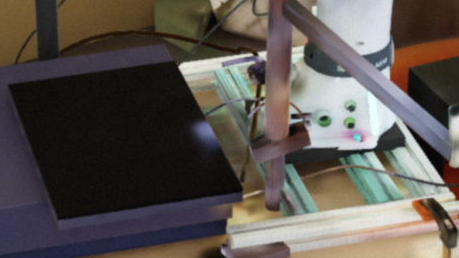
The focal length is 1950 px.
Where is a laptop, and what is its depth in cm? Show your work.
Pixel: (148, 117)
Edges: (31, 157), (211, 129)
Apparent span = sqrt((211 - 31)**2 + (157 - 129)**2) = 182 px
Real span ~ 26.4 cm
Distance = focal length * real span / apparent span = 1950 * 26.4 / 182 = 282.9 cm
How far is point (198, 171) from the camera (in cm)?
269.8
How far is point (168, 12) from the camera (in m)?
4.29
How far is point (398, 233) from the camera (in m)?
2.81
